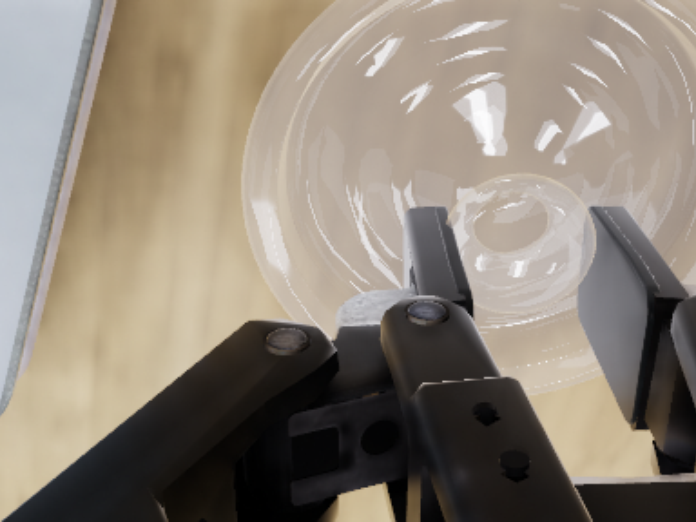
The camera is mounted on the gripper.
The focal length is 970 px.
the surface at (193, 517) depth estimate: 100 millimetres.
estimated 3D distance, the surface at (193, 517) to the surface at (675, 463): 69 millimetres.
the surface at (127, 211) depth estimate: 188 millimetres.
